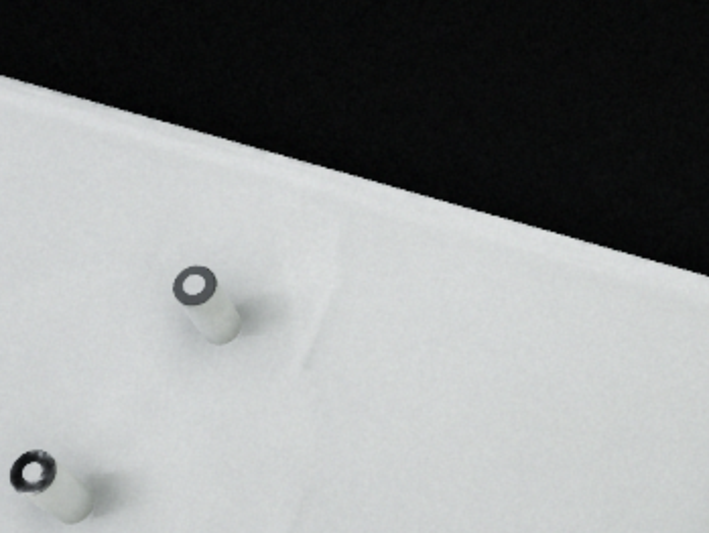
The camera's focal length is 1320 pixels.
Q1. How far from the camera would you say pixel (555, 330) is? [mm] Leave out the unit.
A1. 240

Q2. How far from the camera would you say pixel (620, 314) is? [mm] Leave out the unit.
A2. 239

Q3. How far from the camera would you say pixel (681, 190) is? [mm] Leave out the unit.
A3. 255

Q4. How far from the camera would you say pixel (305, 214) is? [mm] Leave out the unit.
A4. 259

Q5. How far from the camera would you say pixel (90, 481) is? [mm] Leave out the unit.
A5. 243

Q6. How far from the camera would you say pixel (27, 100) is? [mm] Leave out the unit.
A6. 282

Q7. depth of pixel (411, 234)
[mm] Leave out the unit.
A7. 254

